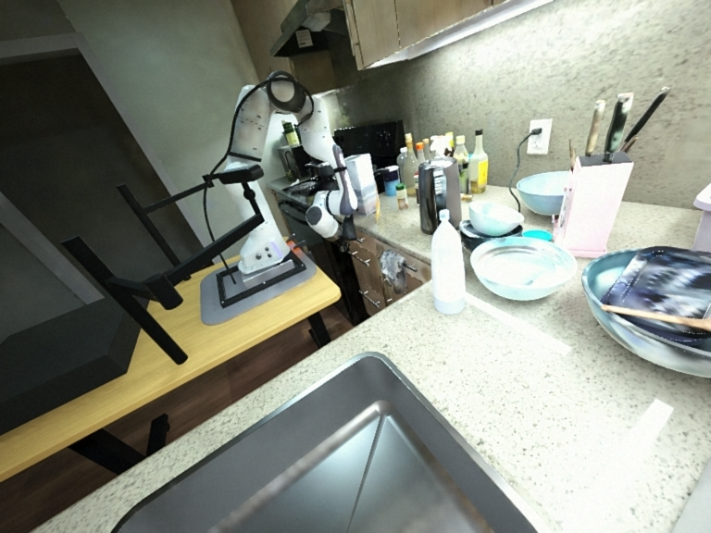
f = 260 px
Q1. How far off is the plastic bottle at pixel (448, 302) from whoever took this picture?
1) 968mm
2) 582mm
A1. 2

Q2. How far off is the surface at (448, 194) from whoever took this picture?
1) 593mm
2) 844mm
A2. 2

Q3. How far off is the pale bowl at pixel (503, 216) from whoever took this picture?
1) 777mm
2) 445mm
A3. 1

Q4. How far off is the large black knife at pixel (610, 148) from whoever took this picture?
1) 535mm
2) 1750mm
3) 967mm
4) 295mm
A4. 1

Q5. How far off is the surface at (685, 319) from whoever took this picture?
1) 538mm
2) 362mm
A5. 2

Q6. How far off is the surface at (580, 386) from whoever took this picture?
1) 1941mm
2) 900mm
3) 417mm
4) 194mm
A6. 3

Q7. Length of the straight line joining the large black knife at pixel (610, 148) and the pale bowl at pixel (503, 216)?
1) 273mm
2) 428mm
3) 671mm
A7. 1

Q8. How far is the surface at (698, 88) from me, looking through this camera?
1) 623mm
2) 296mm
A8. 1

